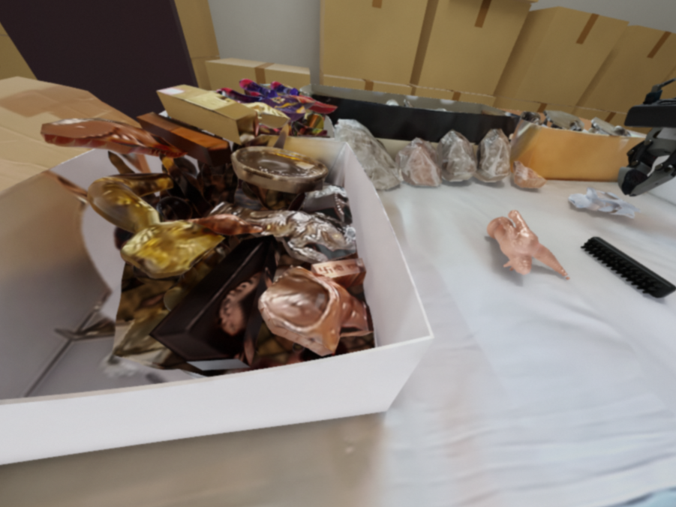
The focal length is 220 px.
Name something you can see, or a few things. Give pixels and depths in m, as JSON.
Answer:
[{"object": "crumpled white sheet", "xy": [620, 205], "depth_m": 0.412}, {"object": "copper colored figurine", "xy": [518, 253], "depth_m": 0.251}, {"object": "dark rectangular block", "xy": [229, 308], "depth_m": 0.147}, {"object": "oval dish", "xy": [277, 163], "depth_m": 0.242}]

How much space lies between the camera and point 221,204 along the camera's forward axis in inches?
9.19

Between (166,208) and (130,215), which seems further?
(166,208)

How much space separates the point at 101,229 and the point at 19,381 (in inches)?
4.69

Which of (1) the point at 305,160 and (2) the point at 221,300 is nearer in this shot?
(2) the point at 221,300

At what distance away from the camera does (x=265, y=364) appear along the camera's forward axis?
0.15 meters

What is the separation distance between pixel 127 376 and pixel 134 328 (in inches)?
1.29

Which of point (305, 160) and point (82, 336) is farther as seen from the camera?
point (305, 160)

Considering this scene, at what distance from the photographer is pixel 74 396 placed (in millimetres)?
70

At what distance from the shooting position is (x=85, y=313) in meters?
0.19

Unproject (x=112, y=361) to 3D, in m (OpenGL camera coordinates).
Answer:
(-0.160, -0.078, -0.168)

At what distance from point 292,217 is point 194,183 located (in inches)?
5.18

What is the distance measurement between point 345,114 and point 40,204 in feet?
1.49

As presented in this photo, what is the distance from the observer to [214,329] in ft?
0.45

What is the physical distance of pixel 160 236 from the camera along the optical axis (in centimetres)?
16.1

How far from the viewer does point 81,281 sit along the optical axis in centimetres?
18.9

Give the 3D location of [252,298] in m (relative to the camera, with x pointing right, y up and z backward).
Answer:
(-0.055, -0.030, -0.150)

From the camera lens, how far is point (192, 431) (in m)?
0.13
